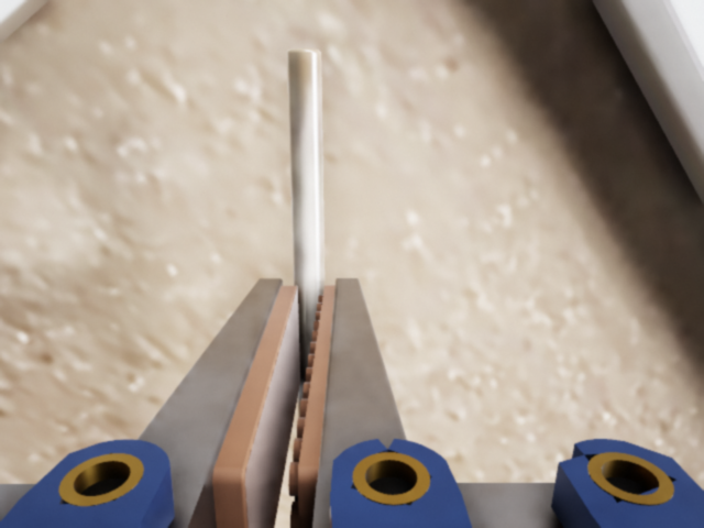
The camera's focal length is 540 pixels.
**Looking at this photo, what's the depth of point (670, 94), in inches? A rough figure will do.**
approx. 5 inches

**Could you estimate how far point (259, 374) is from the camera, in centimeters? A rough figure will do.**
approx. 7 centimeters

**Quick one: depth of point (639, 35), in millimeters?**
approx. 114 millimeters

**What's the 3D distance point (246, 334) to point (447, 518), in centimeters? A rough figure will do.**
approx. 5 centimeters

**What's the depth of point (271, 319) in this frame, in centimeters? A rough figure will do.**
approx. 9 centimeters

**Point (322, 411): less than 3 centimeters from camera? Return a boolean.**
false

